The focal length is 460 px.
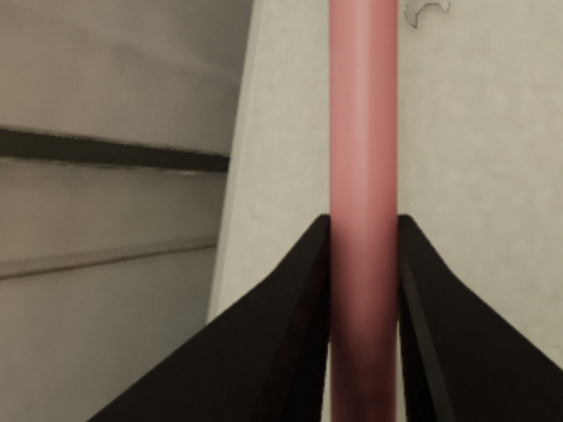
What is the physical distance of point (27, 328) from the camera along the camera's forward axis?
1.208 ft

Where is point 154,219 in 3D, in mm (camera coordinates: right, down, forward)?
(-106, 7, 437)

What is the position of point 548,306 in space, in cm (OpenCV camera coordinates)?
(13.5, 4.9, 21.1)

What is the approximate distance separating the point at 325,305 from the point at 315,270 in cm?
2.1

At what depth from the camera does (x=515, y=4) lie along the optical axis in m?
0.215

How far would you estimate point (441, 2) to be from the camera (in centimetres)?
23.3

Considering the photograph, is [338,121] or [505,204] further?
[505,204]

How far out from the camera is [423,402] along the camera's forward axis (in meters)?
0.092

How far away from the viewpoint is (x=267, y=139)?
29.7 centimetres

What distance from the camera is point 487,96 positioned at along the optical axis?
22.4 cm

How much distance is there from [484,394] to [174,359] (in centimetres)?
3.9

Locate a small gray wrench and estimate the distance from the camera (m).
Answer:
(419, 4), 0.239 m

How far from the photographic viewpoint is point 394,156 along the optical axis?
0.347ft

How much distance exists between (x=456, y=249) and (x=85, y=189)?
275 mm

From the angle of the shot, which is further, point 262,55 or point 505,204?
point 262,55

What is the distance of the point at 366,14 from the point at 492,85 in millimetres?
154

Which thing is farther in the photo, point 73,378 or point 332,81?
point 73,378

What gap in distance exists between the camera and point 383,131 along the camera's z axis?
103 mm
